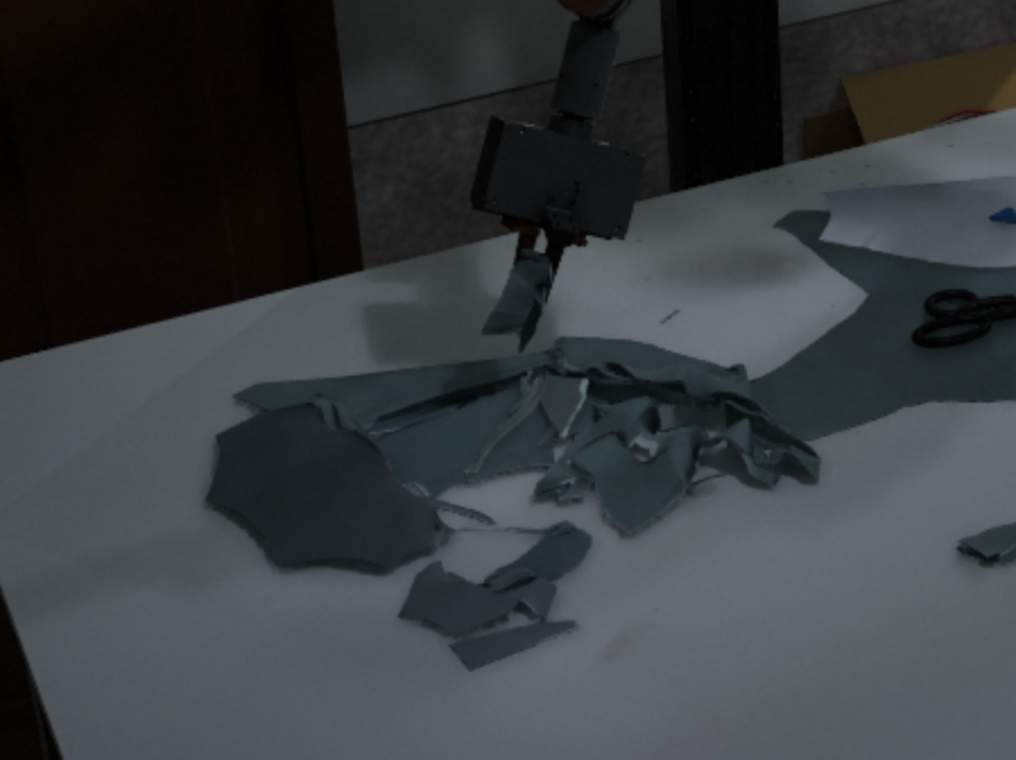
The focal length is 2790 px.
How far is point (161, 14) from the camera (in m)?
3.724
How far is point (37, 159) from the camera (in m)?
3.735
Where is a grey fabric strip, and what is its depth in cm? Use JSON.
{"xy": [517, 304], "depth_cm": 255.3}
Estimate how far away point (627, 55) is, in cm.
409.4
